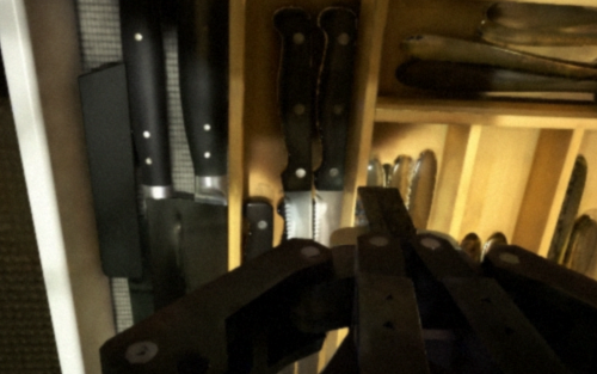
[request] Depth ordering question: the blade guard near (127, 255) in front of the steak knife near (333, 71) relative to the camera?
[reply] no
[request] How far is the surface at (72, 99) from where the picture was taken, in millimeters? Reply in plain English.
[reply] The surface at (72, 99) lies at roughly 270mm from the camera.
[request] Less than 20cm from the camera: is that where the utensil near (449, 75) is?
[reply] no
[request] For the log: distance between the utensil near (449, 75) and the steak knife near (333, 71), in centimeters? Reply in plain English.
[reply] The distance separating the utensil near (449, 75) and the steak knife near (333, 71) is roughly 6.5cm.
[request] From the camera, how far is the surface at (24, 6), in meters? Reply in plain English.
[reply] The surface at (24, 6) sits 0.214m from the camera.
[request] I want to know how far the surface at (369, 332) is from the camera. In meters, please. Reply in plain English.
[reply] In camera coordinates, the surface at (369, 332) has a depth of 0.087m.
